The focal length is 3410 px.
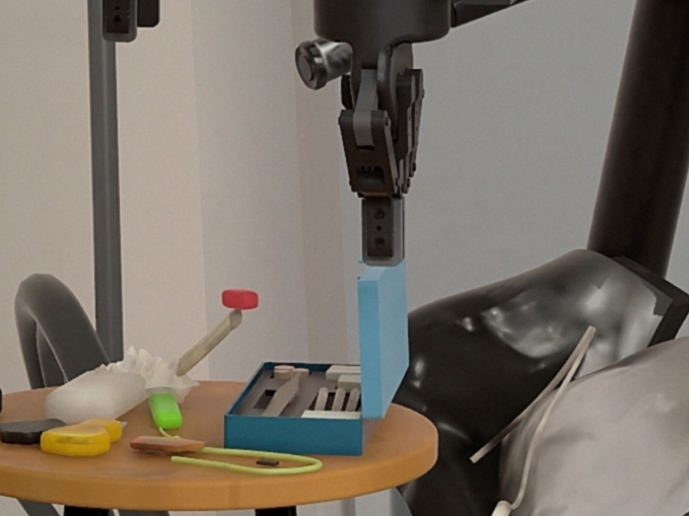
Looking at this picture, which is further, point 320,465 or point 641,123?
point 641,123

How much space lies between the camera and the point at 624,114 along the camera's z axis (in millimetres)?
2749

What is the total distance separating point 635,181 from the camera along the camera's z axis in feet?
9.066

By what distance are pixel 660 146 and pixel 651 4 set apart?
0.398 feet

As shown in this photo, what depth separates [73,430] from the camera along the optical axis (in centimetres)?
200.0

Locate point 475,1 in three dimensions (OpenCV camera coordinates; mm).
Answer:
(69, -136, 1812)

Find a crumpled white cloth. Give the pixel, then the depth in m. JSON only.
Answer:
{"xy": [75, 403], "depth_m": 2.056}

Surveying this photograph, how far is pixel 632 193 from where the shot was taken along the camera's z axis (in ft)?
9.083

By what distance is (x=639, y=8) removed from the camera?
271.0 centimetres

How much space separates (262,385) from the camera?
6.950 ft

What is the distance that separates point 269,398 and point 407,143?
11.41 inches

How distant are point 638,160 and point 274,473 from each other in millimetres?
886

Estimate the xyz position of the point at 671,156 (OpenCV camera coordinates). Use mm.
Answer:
(263, -82, 2753)

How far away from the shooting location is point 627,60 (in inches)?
107.73

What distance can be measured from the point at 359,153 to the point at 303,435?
228 millimetres

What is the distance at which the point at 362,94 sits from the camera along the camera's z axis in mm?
1831
